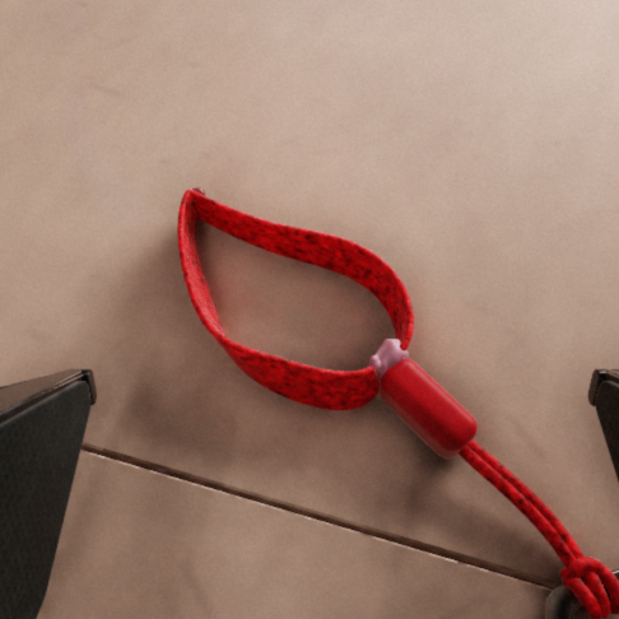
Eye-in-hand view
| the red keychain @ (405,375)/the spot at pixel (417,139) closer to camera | the red keychain @ (405,375) |
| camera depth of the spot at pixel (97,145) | 14.9 cm |
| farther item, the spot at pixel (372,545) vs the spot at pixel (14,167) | the spot at pixel (14,167) |
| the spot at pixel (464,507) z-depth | 11.1 cm |
